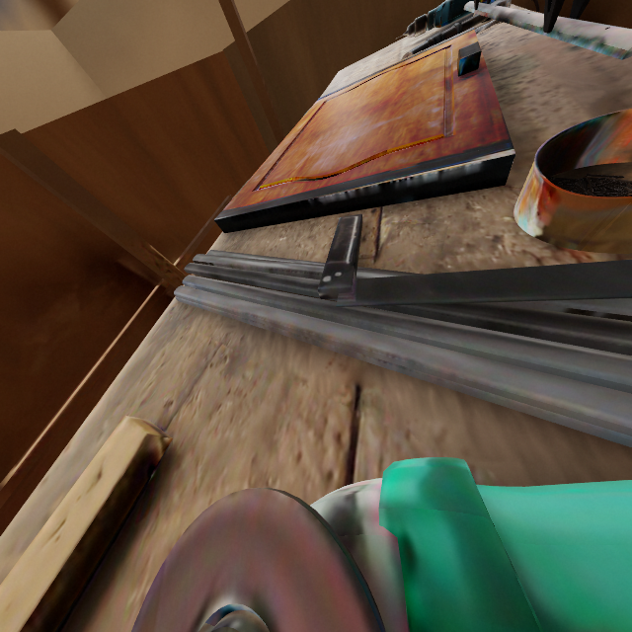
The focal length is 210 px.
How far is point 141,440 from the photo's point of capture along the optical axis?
0.174 metres

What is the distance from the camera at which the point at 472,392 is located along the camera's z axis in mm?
129

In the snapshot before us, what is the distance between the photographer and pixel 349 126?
1.403 feet

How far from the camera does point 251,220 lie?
0.369 meters

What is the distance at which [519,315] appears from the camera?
132 millimetres

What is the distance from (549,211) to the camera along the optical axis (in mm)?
155

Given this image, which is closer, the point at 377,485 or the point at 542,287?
the point at 377,485

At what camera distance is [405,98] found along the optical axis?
404mm

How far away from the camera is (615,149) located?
179 millimetres

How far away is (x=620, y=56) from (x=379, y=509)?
35.0 centimetres

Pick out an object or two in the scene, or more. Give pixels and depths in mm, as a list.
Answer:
- grey try square (564, 284): 131 mm
- flat orange-brown panel (436, 109): 324 mm
- grey metal strip (605, 39): 173 mm
- long grey bar (496, 377): 119 mm
- pale wooden batten (45, 581): 137 mm
- rusty nail can (584, 223): 143 mm

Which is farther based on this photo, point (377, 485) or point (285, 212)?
point (285, 212)

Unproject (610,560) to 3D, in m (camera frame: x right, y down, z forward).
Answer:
(0.065, 0.054, 0.046)

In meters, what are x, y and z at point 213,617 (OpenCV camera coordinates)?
(-0.030, 0.089, 0.062)

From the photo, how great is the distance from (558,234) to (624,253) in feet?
0.126

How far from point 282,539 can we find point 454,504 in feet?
0.173

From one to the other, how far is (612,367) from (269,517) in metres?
0.173

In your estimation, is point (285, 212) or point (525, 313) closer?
point (525, 313)
